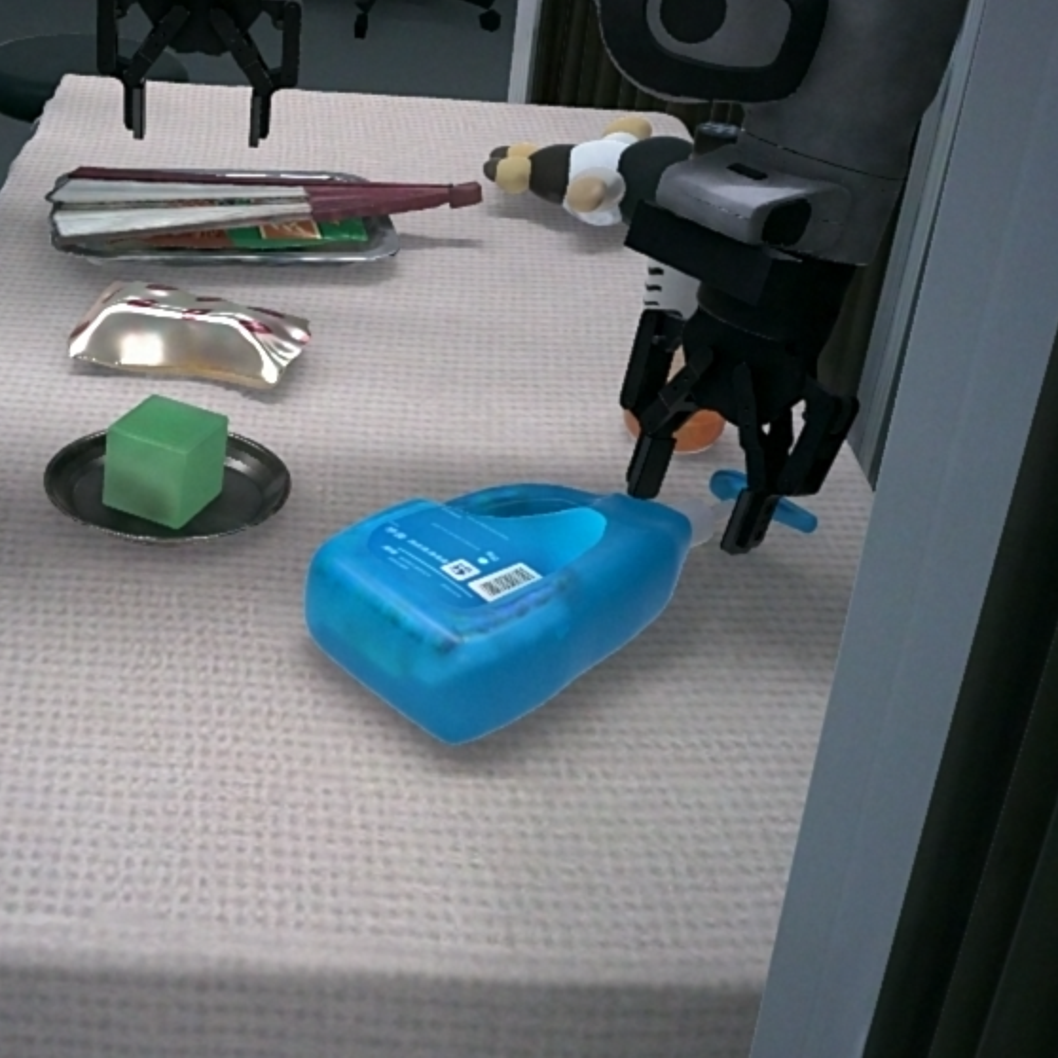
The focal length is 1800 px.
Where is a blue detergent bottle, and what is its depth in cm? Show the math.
Pixel: (571, 571)
Opposite edges: (313, 639), (676, 585)
Span in pixels = √((676 - 313)² + (639 - 585)²) = 367 px
Real span ≈ 19.7 cm
Depth = focal length × real span / span in pixels = 1800 × 19.7 / 367 = 96.6 cm
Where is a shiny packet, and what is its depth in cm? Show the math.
Pixel: (213, 346)
Opposite edges: (83, 318), (299, 351)
Span in pixels = √((299 - 83)² + (351 - 318)²) = 219 px
Real span ≈ 14.6 cm
Depth = focal length × real span / span in pixels = 1800 × 14.6 / 219 = 120.0 cm
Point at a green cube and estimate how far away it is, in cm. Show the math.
Pixel: (164, 433)
Opposite edges: (146, 519), (182, 402)
Span in pixels = √((182 - 146)² + (519 - 402)²) = 122 px
Real span ≈ 7.3 cm
Depth = focal length × real span / span in pixels = 1800 × 7.3 / 122 = 107.7 cm
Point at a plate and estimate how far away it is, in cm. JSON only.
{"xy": [78, 499], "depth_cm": 105.0}
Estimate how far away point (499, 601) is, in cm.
87.1
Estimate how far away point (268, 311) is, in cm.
121.8
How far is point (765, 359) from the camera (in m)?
0.960
